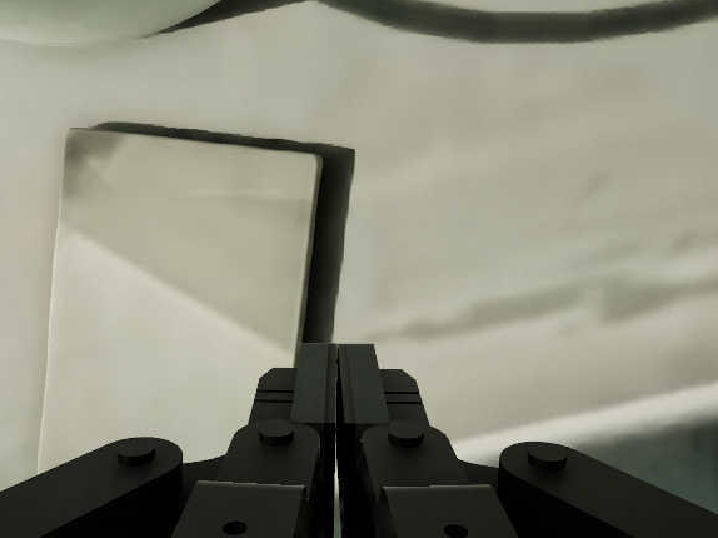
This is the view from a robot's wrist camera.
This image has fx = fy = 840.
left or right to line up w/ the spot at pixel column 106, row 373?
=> left
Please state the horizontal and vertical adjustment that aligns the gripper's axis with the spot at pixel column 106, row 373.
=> left by 8.0cm, then down by 4.9cm
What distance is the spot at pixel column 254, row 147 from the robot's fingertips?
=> 14.9cm
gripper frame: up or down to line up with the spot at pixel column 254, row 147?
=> up
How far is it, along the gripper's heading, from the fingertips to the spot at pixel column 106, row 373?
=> 13.6cm
